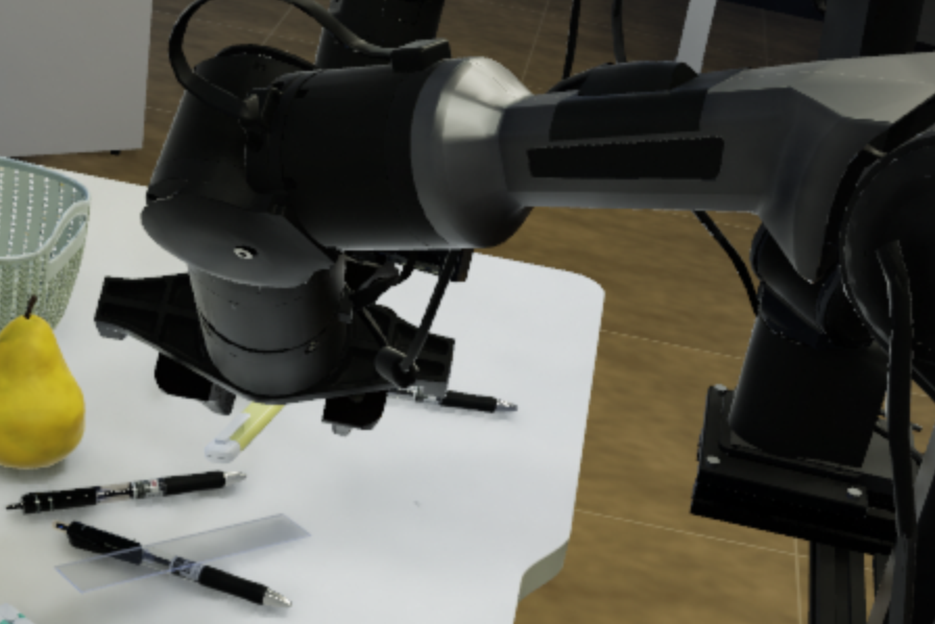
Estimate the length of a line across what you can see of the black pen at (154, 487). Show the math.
Physical size ≈ 14.8 cm
Edges: (0, 507), (246, 476)
Size in pixels = √((246 − 0)² + (507 − 476)²) = 248 px
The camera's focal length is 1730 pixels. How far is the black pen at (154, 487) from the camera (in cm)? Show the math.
Depth = focal length × physical size ÷ size in pixels = 1730 × 14.8 ÷ 248 = 103.2 cm
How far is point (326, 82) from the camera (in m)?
0.53
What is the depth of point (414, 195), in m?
0.51
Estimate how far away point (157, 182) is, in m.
0.55
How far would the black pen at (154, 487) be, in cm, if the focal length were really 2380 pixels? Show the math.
Depth = focal length × physical size ÷ size in pixels = 2380 × 14.8 ÷ 248 = 142.0 cm
